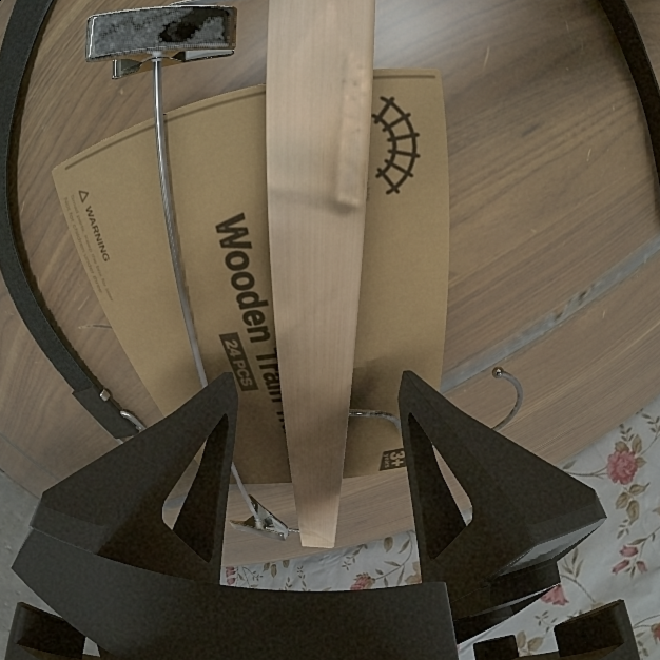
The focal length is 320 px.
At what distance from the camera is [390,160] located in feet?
0.294

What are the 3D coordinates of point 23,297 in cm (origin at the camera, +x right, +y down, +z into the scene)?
(-22.9, -2.5, 16.4)

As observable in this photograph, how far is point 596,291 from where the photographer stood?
0.616 ft

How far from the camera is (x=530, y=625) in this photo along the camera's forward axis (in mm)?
212

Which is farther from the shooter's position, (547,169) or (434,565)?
(547,169)

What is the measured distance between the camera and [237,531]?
392 millimetres

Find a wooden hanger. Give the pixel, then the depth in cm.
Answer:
(308, 154), 7.8 cm

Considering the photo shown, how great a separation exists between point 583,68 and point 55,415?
1.739 feet

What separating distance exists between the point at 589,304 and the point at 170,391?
28.8 centimetres

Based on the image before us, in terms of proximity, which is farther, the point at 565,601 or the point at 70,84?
the point at 565,601

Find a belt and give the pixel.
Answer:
(92, 400)

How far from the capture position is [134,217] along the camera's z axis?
95mm

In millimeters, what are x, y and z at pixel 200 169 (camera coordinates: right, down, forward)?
(-41, -51, 88)

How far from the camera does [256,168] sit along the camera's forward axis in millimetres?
90

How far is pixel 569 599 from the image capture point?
20.5 centimetres

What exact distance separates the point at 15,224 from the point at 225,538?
0.484 m

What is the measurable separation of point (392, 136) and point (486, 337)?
166mm

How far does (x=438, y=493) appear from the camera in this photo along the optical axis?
0.286 feet

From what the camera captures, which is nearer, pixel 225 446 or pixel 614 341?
pixel 225 446
